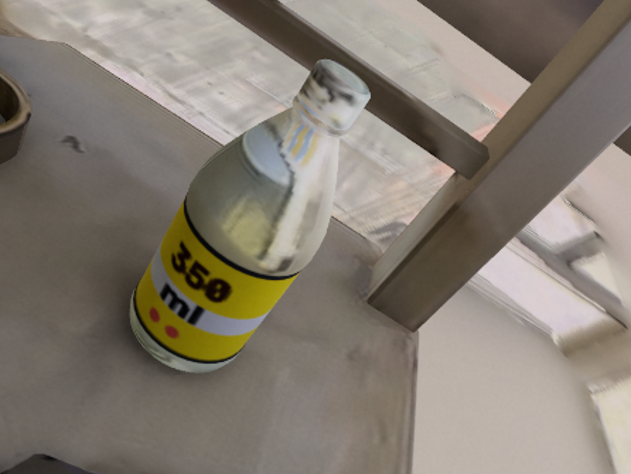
depth from camera for the bottle at (283, 164)
About 24.3 centimeters
What distance is the surface at (224, 203) from the camera at?
About 24.8 centimeters
How far off is the surface at (337, 102) from whoever took this picture?
About 23.4 centimeters
